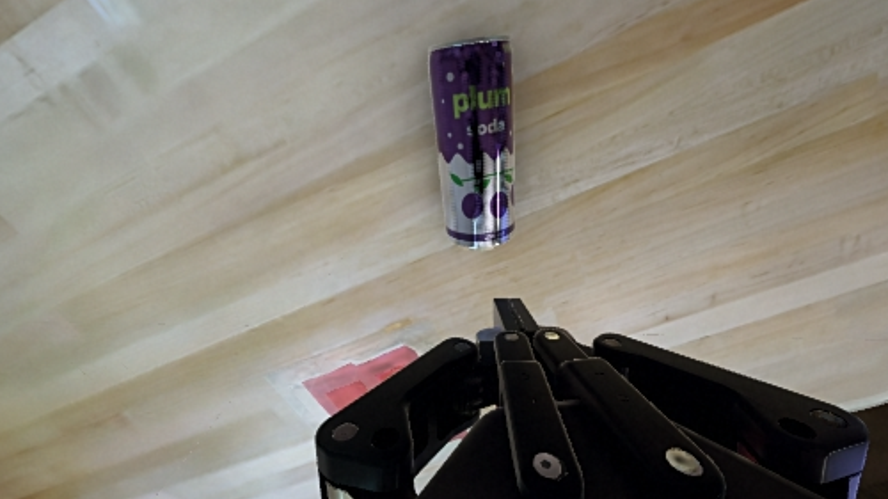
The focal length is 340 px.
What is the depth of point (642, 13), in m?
0.23
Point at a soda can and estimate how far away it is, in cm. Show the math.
Pixel: (482, 84)
Edge pixels: (470, 39), (474, 250)
Span in the image = √((474 - 470)² + (250 - 39)²) = 211 px
Physical span ≈ 13.0 cm
Depth = focal length × physical span / span in the image = 340 × 13.0 / 211 = 20.9 cm
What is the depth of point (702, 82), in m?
0.24
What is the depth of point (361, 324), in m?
0.33
